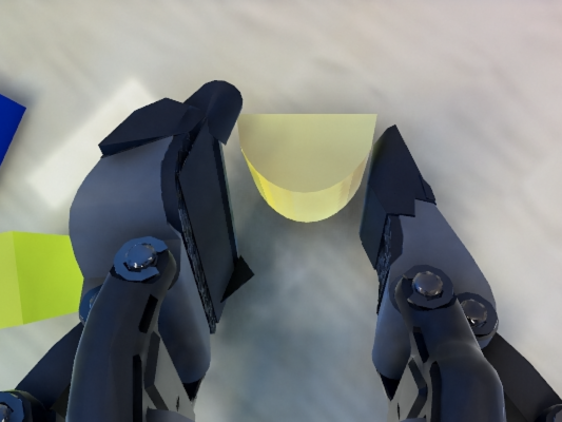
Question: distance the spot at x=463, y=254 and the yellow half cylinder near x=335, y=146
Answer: My estimate is 3.8 cm.

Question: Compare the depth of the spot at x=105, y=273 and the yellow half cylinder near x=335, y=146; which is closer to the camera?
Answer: The spot at x=105, y=273, I think.

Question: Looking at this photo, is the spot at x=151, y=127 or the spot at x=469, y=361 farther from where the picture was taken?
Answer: That would be the spot at x=151, y=127.

